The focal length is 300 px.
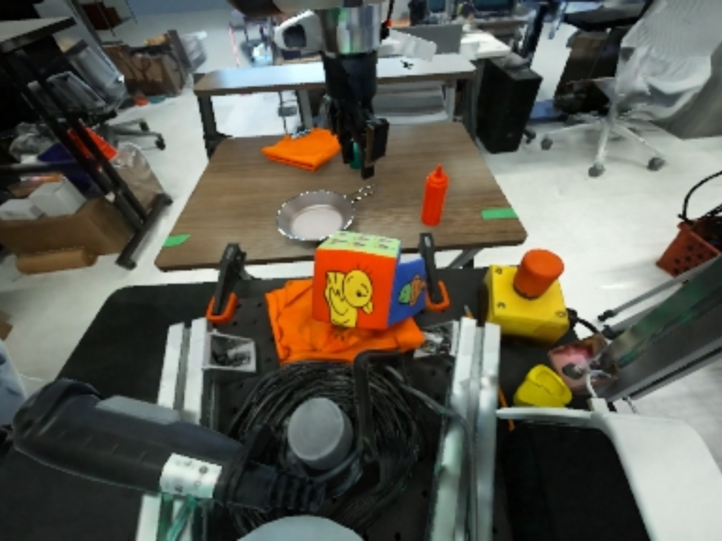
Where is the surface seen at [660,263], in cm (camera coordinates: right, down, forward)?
(131.6, -3.0, 128.9)

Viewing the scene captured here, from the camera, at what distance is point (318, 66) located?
2.414 feet

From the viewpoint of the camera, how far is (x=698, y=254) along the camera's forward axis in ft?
3.65

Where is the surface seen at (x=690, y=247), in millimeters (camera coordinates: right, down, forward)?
(1274, -92, 1131)

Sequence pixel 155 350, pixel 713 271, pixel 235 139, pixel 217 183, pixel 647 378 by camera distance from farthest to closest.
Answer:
pixel 235 139
pixel 217 183
pixel 155 350
pixel 647 378
pixel 713 271

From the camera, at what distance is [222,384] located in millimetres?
320

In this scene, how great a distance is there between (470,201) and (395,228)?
16.1 cm

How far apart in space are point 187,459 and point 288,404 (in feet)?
0.25

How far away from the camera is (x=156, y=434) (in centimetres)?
22.4

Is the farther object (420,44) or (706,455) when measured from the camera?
(420,44)

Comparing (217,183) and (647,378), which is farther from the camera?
(217,183)

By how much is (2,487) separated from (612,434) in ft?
1.70

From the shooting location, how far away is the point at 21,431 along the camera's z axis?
23.0 cm

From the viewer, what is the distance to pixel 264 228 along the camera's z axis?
552 millimetres

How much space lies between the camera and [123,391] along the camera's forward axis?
337 millimetres

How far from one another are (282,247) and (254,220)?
0.10 metres

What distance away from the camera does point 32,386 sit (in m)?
0.65

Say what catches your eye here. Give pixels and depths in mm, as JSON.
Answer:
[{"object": "silver pan", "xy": [333, 215], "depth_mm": 562}, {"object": "black white rounded box", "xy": [574, 464], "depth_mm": 201}, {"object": "coiled black cable", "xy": [386, 417], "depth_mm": 248}, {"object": "yellow emergency stop box", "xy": [510, 301], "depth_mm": 314}, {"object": "grey cylinder", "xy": [320, 444], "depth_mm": 207}, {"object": "colourful soft cube", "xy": [369, 292], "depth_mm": 284}]
